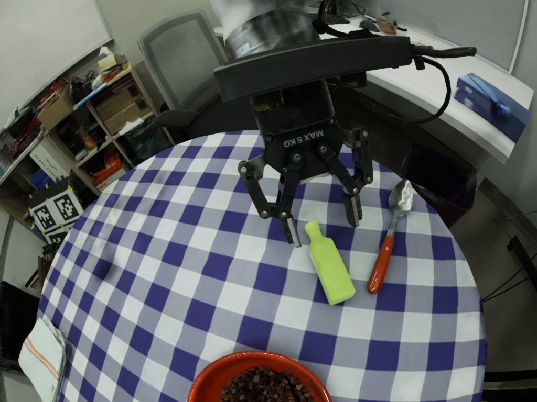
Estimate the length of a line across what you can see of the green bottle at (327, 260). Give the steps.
Physical size ≈ 3.8 cm
Opposite edges: (314, 266), (340, 255)
Apparent size = sqrt((340 - 314)^2 + (266 - 255)^2) = 28 px
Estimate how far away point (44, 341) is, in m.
0.265
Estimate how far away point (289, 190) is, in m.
0.220
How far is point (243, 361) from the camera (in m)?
0.227
